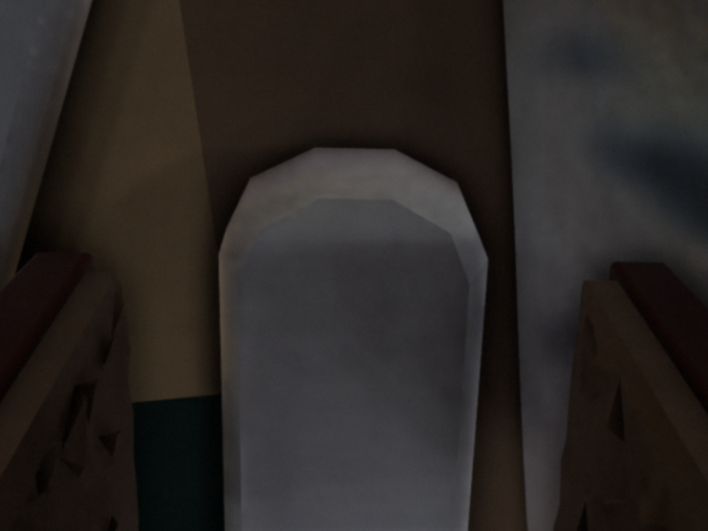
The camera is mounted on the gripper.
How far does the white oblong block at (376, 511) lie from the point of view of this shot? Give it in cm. 8.0 centimeters
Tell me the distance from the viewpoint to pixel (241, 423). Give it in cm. 7.8 centimeters
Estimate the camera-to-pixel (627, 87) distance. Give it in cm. 6.9 centimeters
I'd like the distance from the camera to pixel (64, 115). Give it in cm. 7.8 centimeters
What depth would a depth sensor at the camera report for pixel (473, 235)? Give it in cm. 7.5 centimeters
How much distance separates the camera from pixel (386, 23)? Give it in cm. 7.6 centimeters
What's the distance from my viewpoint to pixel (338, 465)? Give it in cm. 7.9 centimeters
